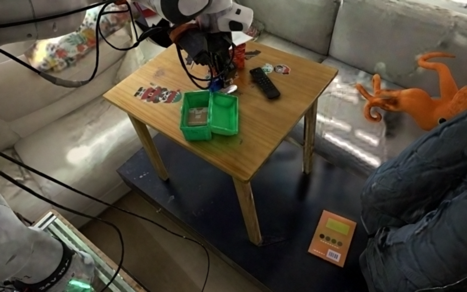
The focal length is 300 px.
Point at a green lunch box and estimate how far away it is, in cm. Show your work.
Position in the image: (225, 107)
Opposite edges: (181, 115), (237, 115)
Span in the image = 237 - 181 = 56 px
Real span ~ 15.8 cm
Depth = focal length * real span / span in the image = 300 * 15.8 / 56 = 84.6 cm
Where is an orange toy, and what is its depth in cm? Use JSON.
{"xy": [440, 106], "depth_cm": 126.0}
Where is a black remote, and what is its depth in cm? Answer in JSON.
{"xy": [259, 77], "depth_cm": 96.3}
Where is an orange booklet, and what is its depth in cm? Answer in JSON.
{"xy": [324, 239], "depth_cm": 116.1}
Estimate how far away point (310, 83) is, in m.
0.940
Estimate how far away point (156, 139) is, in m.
1.592
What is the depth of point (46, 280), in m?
0.713
